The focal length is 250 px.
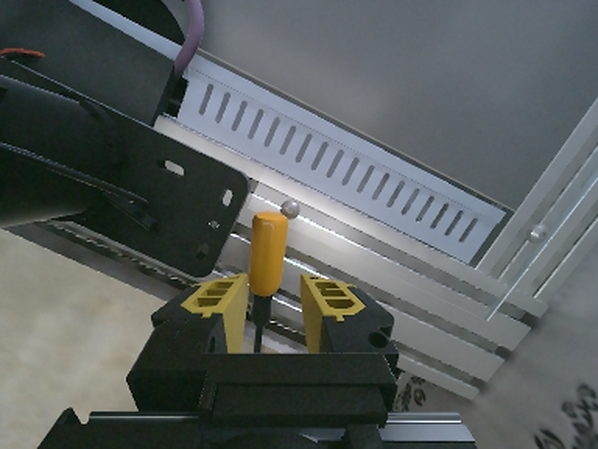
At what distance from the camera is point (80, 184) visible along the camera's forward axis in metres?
0.10

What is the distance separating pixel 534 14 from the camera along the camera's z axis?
0.15 metres

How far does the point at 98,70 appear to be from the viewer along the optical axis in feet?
0.42

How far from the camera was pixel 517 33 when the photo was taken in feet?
0.49

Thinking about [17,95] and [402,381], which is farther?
[402,381]

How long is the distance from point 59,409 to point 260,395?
0.785 ft

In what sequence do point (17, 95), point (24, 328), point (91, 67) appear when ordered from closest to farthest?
1. point (17, 95)
2. point (91, 67)
3. point (24, 328)

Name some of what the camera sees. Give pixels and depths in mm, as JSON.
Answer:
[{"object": "orange-handled screwdriver", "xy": [276, 226], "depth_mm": 137}]

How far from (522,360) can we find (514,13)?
216 millimetres

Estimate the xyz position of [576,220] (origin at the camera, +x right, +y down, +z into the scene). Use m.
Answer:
(0.175, -0.003, 0.180)

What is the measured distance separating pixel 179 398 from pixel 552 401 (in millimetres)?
218

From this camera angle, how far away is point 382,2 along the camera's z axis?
0.14 meters

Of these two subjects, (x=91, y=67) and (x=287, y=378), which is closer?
(x=287, y=378)

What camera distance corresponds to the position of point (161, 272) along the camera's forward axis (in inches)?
7.31

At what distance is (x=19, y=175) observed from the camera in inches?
2.95

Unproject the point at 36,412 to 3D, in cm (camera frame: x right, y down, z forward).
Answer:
(-21.2, 15.0, 17.2)

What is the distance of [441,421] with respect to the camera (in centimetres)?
6.5

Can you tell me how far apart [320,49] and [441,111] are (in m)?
0.08
